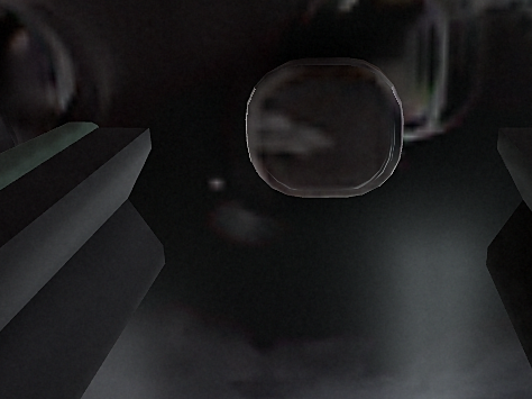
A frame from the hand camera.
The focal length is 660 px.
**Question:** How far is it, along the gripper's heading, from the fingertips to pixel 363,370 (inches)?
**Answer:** About 2.8 inches.

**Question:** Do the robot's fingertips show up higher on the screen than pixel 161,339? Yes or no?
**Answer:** Yes.

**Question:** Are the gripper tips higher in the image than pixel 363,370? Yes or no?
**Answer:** Yes.

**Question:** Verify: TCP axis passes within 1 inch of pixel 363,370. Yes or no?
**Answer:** No.

